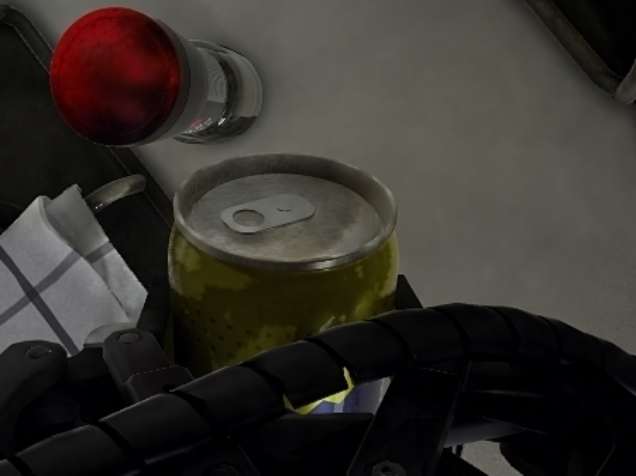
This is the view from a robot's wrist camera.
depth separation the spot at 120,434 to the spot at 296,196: 7.5 centimeters
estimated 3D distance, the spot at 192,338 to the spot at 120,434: 6.5 centimeters
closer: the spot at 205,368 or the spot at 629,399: The spot at 629,399
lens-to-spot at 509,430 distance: 15.4 centimeters
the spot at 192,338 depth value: 17.9 centimeters
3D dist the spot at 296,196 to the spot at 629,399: 8.5 centimeters
